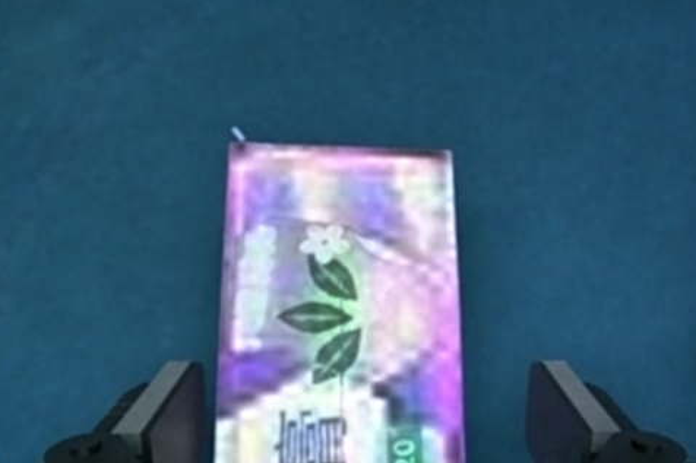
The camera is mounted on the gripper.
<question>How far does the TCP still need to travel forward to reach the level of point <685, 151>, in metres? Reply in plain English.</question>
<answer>0.071m.</answer>
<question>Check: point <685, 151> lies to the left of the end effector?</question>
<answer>nope</answer>
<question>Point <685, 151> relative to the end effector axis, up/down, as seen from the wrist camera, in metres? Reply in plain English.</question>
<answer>That's 0.051m up, gripper frame.</answer>
